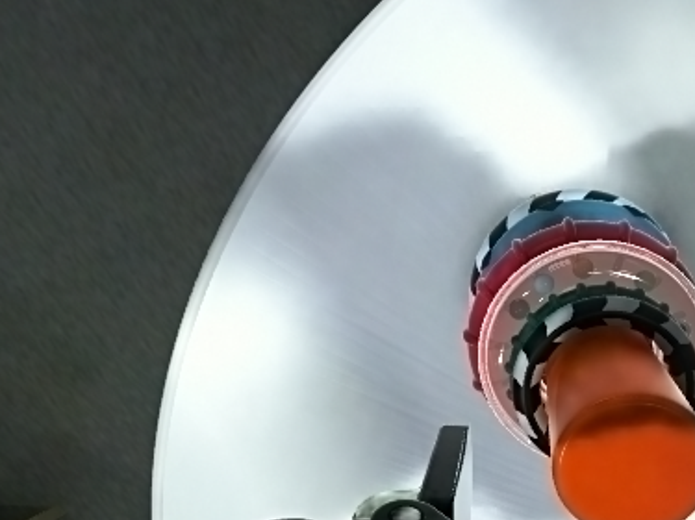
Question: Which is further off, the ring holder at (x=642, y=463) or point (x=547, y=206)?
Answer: point (x=547, y=206)

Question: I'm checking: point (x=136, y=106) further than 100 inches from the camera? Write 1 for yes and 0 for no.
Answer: 0

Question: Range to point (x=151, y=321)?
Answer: 63.8 inches

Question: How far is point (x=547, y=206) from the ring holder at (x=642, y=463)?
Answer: 6.2 inches

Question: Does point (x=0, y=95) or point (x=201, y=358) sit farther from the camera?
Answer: point (x=0, y=95)

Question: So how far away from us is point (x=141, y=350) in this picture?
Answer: 64.6 inches

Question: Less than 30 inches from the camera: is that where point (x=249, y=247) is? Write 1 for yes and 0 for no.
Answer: 1

